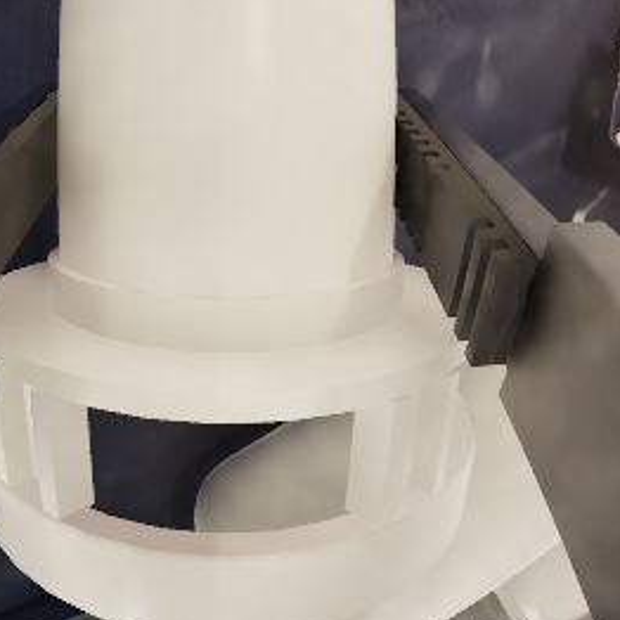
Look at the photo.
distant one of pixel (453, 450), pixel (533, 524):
pixel (533, 524)
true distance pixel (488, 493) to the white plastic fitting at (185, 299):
9.0 centimetres
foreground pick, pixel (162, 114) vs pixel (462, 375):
pixel (162, 114)
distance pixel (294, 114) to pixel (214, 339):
2.7 centimetres
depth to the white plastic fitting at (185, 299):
6.7 centimetres
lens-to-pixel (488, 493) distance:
12.6 centimetres
